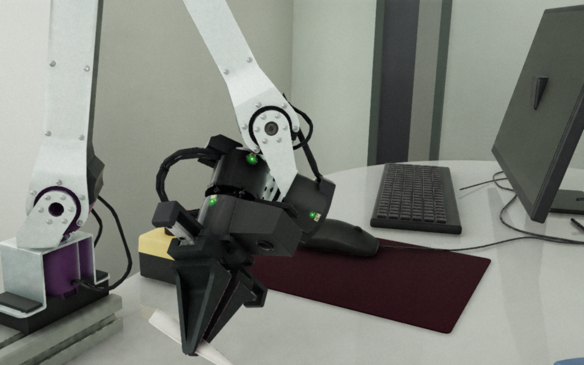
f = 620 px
[INFO] distant one of the keyboard at pixel (405, 190), the spot at pixel (377, 175): the spot at pixel (377, 175)
[INFO] the spot at pixel (208, 339) compared to the spot at pixel (198, 61), nearer: the spot at pixel (208, 339)
[INFO] the spot at pixel (183, 190) depth: 241 centimeters
[INFO] greater camera distance (the spot at pixel (1, 203), the spot at pixel (566, 271)): the spot at pixel (1, 203)
[INFO] direct distance the spot at pixel (377, 175)–the keyboard at pixel (405, 190): 20 centimeters
[INFO] straight-line distance the spot at pixel (1, 203) to the spot at pixel (198, 61): 86 centimeters
